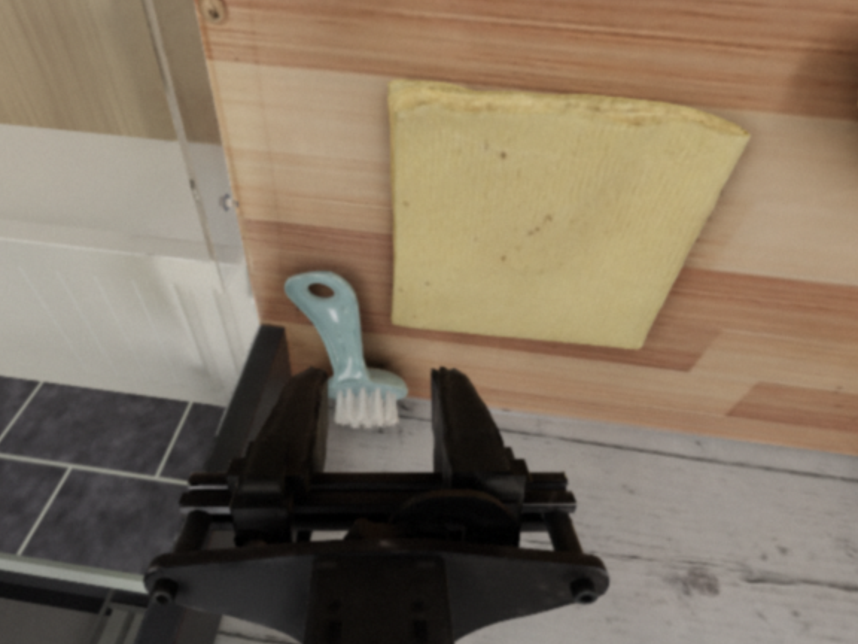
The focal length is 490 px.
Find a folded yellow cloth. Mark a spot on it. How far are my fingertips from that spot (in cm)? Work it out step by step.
Where the fingertips would meet: at (378, 394), depth ~ 16.8 cm
Folded yellow cloth: at (575, 190), depth ~ 16.2 cm
Forward = object depth - fingertip depth = 16.2 - 16.8 = -0.6 cm
Right of the fingertips ~ 6.5 cm
Down from the fingertips ~ -6.8 cm
Distance = sqrt(forward**2 + right**2 + down**2) = sqrt((-0.6)**2 + 6.5**2 + (-6.8)**2) = 9.4 cm
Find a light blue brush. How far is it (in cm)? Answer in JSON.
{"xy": [344, 345], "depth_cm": 23.3}
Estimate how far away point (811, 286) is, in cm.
18.5
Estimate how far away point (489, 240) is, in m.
0.182
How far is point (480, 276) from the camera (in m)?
0.195
